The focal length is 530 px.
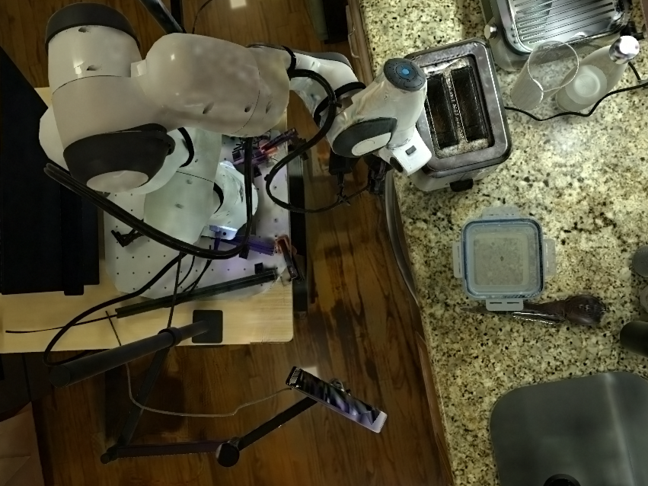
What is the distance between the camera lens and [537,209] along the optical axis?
1221 millimetres

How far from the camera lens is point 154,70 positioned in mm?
588

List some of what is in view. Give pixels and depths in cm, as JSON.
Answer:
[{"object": "dark brown utensil", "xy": [589, 314], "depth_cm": 119.0}, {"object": "clear drinking glass", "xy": [544, 59], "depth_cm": 114.0}, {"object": "black bottle", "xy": [630, 337], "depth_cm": 113.2}, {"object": "container lid", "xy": [527, 244], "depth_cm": 115.7}]

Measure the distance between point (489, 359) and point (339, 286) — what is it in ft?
3.293

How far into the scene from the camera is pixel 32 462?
2.067 metres

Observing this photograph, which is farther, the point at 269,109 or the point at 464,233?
the point at 464,233

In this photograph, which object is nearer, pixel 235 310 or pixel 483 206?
pixel 483 206

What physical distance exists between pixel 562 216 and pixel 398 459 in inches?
51.19

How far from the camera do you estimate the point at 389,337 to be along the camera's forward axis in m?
2.131

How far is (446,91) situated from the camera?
1.089m

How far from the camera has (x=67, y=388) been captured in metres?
2.238

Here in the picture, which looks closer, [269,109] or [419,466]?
[269,109]

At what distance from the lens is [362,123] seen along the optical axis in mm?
828

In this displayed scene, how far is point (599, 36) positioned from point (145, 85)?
38.91 inches

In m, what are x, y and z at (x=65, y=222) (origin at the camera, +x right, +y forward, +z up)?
(-0.576, 1.190, 0.045)

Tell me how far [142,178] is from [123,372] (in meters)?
1.832

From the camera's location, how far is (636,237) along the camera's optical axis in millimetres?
1198

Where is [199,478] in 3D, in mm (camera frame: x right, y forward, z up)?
(-511, 2167, -970)
